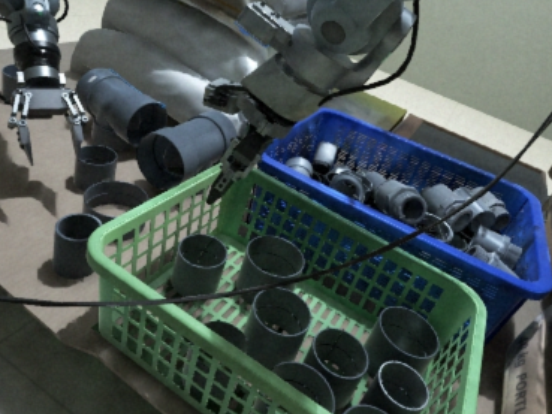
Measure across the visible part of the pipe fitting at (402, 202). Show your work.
Actual size: about 10.1 cm
Endpoints: (375, 192), (426, 211)
Apparent size = sqrt((426 - 375)^2 + (211 - 192)^2) = 54 px
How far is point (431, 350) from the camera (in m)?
0.63
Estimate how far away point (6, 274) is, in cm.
61.0
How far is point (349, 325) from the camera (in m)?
0.70
